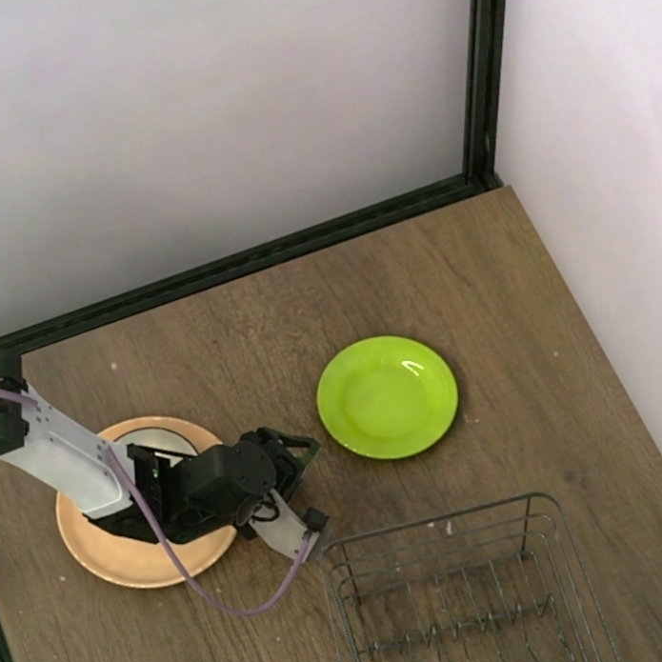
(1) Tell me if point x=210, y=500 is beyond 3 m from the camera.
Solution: no
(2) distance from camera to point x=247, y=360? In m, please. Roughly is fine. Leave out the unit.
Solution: 2.3
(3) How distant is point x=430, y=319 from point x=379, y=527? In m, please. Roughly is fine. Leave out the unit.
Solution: 0.3
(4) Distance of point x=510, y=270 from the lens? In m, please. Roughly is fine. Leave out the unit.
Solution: 2.4
